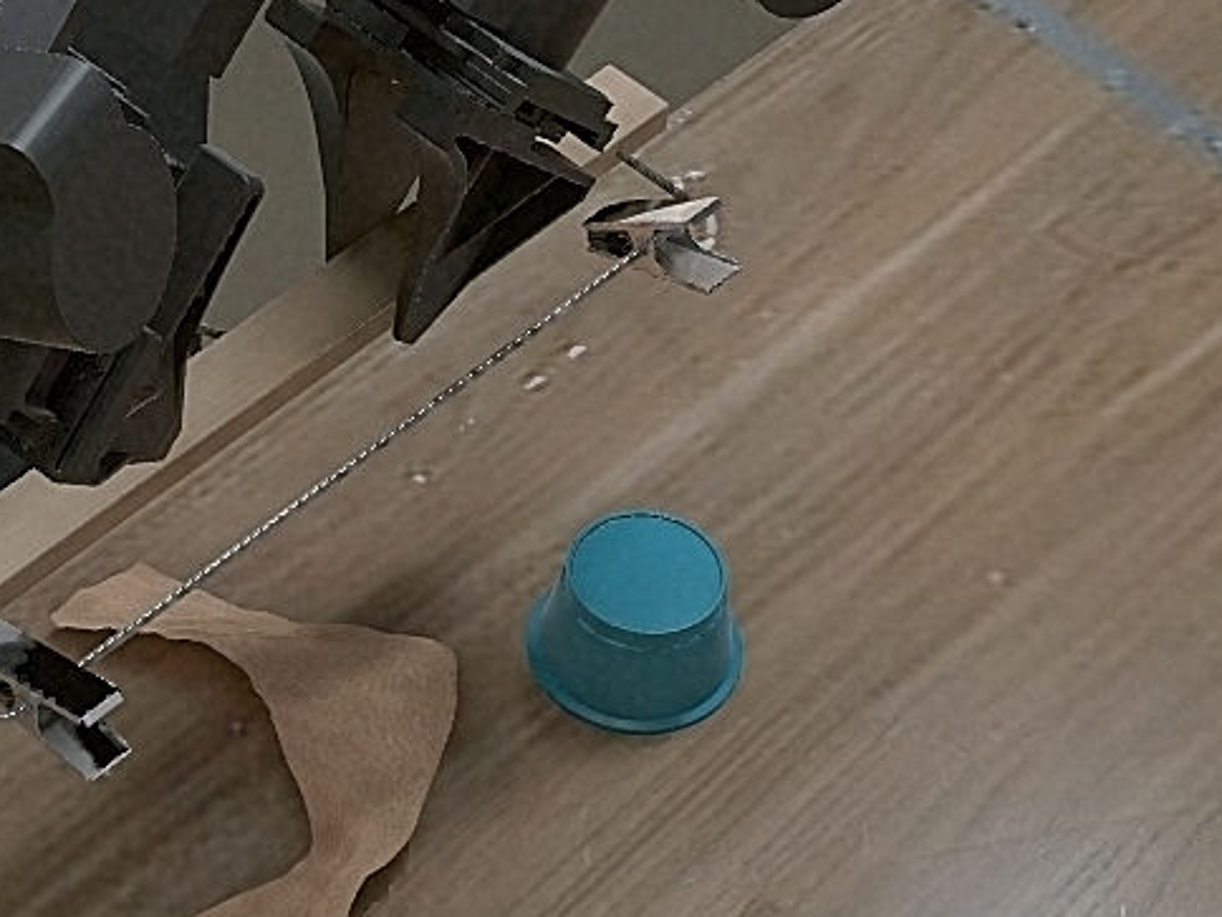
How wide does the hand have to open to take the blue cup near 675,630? 7 cm.
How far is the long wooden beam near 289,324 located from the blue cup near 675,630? 18 cm.
